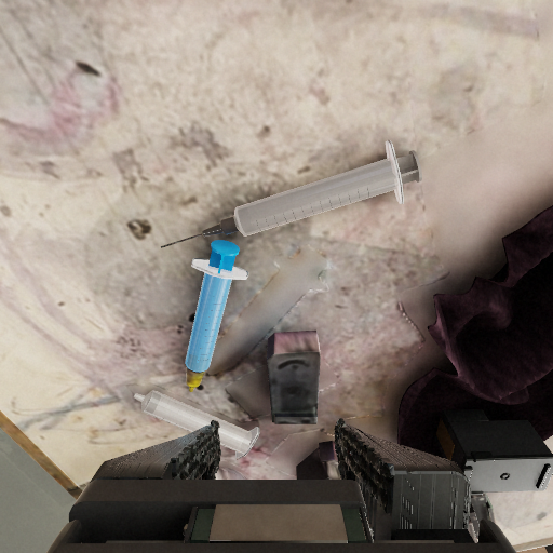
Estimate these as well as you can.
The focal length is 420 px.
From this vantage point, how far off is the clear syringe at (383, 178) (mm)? Looks like 189mm.
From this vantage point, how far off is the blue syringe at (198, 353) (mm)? Looks like 239mm.
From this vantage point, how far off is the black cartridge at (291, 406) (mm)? Looks like 252mm.
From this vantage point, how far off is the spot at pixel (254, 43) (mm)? Looks like 176mm.
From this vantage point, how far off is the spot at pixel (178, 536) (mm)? Looks like 100mm.
